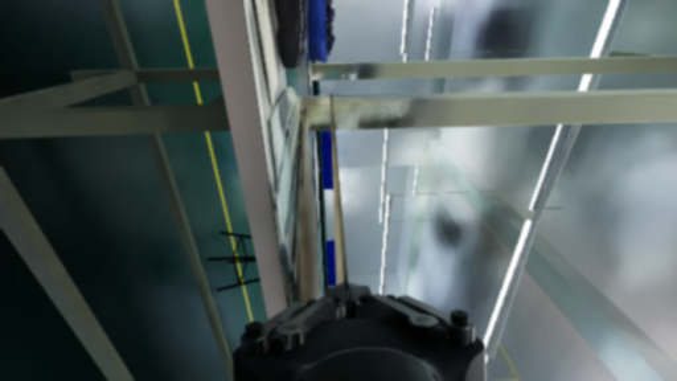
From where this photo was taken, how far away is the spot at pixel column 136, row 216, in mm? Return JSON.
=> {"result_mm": 1298}
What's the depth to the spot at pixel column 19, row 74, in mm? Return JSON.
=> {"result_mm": 818}
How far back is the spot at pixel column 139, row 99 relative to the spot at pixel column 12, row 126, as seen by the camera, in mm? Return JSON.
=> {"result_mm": 534}
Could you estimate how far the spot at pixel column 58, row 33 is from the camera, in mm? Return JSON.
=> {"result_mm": 948}
